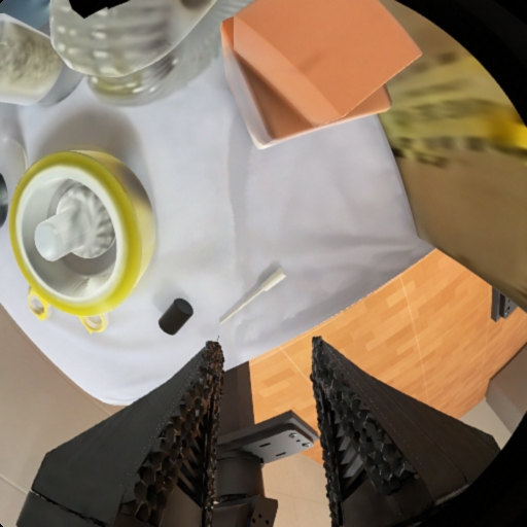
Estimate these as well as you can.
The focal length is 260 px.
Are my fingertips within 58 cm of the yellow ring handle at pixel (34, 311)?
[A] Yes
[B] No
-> A
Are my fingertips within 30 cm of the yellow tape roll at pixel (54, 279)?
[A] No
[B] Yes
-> B
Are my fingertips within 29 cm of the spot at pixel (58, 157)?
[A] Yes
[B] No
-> A
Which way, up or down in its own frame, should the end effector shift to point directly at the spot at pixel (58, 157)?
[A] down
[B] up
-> B
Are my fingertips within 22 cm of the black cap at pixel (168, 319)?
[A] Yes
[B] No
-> A
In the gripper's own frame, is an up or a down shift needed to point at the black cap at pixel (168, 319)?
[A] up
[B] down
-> B
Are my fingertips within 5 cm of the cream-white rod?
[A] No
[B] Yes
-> A
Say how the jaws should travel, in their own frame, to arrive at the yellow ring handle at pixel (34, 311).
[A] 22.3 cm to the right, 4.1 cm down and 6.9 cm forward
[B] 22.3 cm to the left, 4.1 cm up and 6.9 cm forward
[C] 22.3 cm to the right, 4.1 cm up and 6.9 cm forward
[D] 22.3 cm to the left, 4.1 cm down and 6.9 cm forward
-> D
